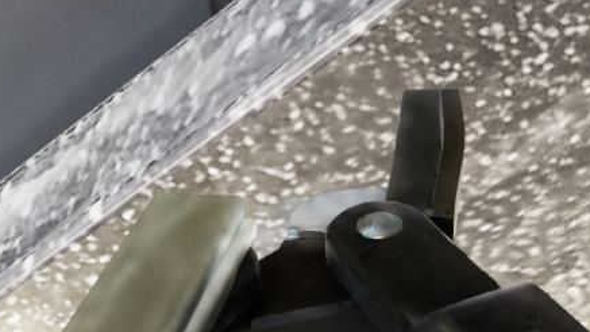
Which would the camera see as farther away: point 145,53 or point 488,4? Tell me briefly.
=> Point 145,53 lies farther out.
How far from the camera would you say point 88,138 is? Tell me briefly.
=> Estimated at 26.3cm.
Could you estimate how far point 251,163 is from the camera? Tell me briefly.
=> Maybe 23.9cm.
